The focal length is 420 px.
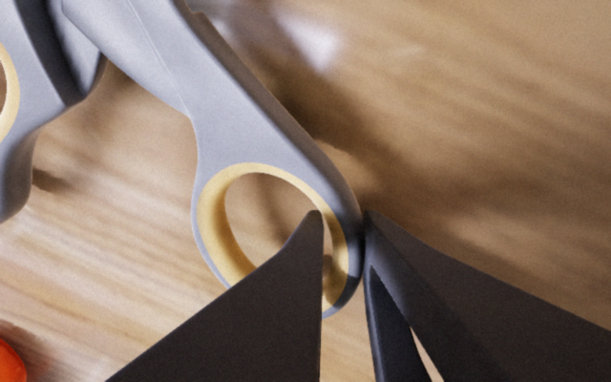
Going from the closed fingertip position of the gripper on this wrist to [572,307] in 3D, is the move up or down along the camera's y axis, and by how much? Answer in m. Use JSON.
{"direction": "down", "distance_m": 0.021}

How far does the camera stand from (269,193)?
121mm

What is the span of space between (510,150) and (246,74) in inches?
2.48

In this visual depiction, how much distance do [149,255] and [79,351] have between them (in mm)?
76

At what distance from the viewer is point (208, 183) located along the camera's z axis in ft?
0.316

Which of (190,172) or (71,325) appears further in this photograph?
(71,325)

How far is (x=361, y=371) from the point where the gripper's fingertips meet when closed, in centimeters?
6.5

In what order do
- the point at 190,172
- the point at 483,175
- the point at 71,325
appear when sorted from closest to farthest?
the point at 483,175 → the point at 190,172 → the point at 71,325

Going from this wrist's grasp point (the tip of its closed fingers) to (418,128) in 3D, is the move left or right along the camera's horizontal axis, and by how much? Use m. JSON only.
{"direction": "right", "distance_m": 0.018}

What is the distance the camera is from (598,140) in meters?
0.094

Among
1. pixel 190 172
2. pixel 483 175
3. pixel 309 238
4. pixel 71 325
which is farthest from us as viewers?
pixel 71 325

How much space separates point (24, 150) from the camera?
0.110 metres

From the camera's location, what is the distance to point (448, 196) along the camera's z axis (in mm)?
108

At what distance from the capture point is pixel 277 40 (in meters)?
0.101

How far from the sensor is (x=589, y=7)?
0.083 meters

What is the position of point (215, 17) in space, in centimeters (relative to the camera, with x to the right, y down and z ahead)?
(-2.2, -4.2, 10.2)

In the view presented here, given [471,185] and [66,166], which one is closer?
[471,185]

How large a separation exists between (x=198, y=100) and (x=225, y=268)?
0.146 feet

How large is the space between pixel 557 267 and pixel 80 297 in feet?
0.540

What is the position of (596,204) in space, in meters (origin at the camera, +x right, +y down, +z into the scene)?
(0.069, 0.003, 0.100)

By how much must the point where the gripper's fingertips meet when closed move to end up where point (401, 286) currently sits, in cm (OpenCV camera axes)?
(0.7, 0.5, -3.9)

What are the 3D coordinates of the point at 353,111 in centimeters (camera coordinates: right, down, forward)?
(1.2, -2.0, 10.4)

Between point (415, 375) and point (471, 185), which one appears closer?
point (415, 375)

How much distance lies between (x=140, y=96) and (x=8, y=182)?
0.135ft

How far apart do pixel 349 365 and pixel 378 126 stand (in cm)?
8.7

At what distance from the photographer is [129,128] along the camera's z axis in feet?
0.403

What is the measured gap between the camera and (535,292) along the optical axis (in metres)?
0.115
